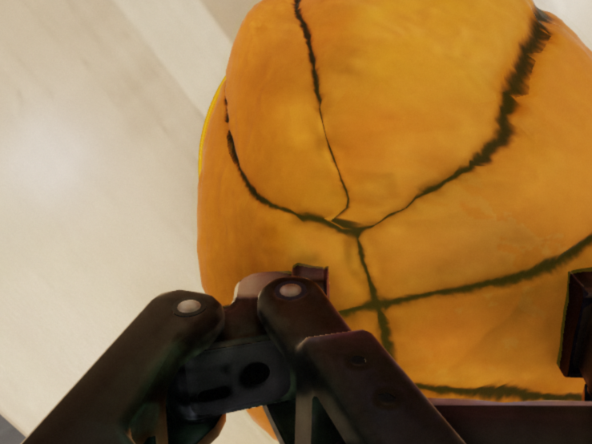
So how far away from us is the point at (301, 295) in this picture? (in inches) roughly 4.6 in
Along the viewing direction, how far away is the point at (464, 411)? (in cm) roughly 9.4 cm
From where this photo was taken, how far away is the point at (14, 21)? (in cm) roughly 24.2 cm
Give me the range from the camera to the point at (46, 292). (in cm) roughly 28.9 cm
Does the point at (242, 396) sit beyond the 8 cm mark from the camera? yes
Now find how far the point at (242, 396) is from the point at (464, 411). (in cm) roughly 4.3 cm
